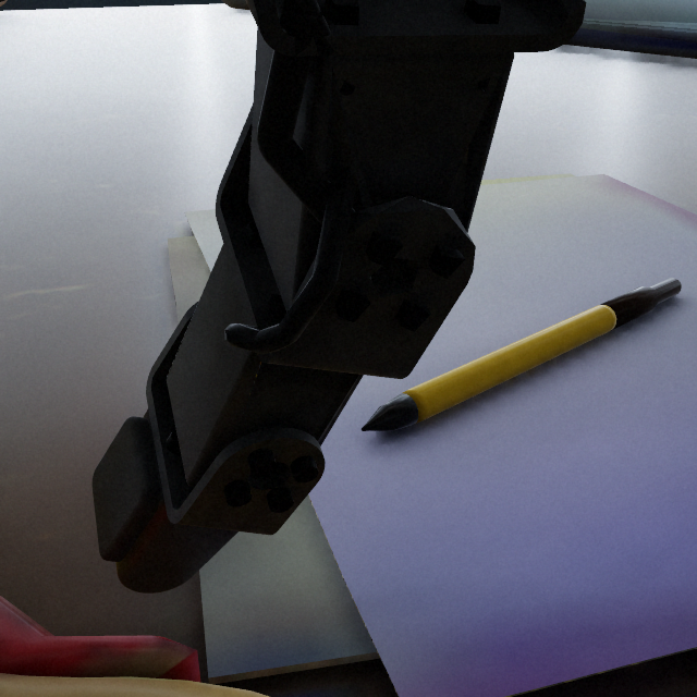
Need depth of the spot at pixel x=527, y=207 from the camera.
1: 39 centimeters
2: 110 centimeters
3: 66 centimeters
1
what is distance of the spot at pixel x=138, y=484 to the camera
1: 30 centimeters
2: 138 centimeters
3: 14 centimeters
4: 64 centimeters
3
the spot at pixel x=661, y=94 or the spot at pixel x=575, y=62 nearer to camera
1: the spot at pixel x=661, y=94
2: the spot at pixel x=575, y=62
1
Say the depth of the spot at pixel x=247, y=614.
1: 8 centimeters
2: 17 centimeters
2
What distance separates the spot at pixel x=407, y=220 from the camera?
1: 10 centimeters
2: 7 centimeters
1
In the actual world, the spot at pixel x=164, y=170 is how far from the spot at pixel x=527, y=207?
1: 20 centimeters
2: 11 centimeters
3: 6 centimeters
1
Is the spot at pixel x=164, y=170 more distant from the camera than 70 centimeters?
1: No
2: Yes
1
